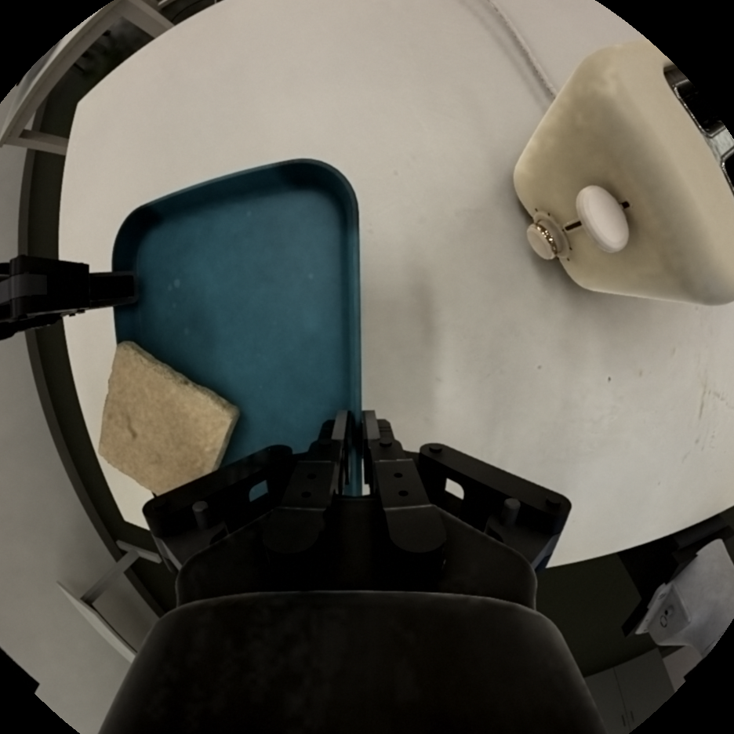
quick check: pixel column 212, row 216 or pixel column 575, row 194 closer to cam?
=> pixel column 575, row 194
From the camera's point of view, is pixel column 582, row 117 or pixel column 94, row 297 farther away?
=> pixel column 94, row 297
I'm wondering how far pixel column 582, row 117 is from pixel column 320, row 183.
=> 130 mm
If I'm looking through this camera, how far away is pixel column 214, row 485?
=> 83 mm
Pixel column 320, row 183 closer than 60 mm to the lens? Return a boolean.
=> false
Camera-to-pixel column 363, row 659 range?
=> 18 mm
